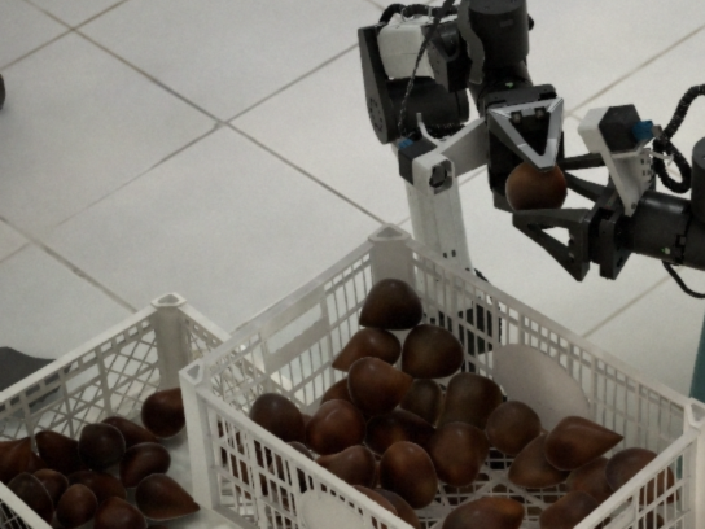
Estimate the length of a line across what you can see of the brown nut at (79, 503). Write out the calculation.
Actual size ≈ 4.5 cm
Opposite edges: (60, 523), (91, 492)
Apparent size = √((91 − 60)² + (523 − 492)²) = 44 px
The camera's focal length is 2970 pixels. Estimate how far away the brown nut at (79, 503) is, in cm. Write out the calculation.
Distance from the camera = focal length × actual size / apparent size = 2970 × 4.5 / 44 = 303.8 cm
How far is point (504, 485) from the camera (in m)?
2.68
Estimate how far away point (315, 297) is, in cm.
268.1
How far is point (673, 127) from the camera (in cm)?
251.2
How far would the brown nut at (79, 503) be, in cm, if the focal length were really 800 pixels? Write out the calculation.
Distance from the camera = focal length × actual size / apparent size = 800 × 4.5 / 44 = 81.8 cm
